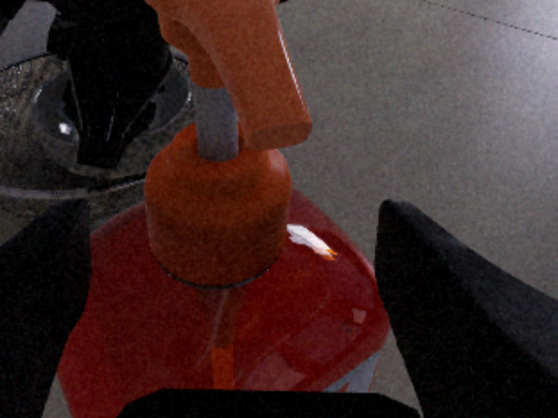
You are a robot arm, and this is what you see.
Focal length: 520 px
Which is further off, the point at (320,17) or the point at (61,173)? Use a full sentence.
Between the point at (320,17) and the point at (61,173), the more distant from the lens is the point at (320,17).
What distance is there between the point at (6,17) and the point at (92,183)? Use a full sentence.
The distance from the point at (6,17) to the point at (92,183) is 195 mm.
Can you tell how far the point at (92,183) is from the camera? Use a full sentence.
The camera sees the point at (92,183) at a depth of 431 mm.
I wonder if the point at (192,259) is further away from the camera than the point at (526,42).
No
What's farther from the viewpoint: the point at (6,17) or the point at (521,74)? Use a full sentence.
Out of the point at (6,17) and the point at (521,74), the one further from the camera is the point at (521,74).
